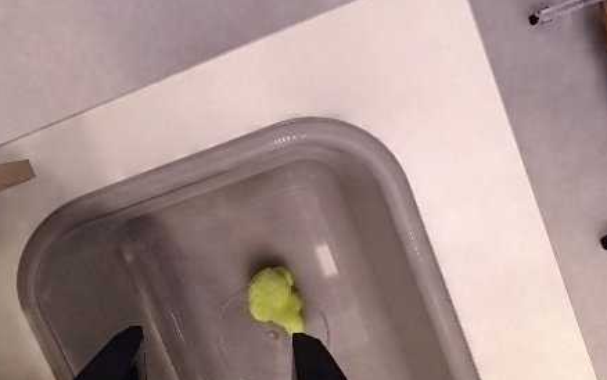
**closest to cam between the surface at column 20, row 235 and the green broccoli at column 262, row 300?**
The surface at column 20, row 235

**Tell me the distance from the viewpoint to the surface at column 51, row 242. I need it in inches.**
7.3 in

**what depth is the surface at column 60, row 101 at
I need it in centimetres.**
83.1 cm

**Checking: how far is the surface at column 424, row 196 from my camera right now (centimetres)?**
19.4 cm

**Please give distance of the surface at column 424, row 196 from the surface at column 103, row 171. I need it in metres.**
0.140 m

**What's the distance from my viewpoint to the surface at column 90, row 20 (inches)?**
31.8 in

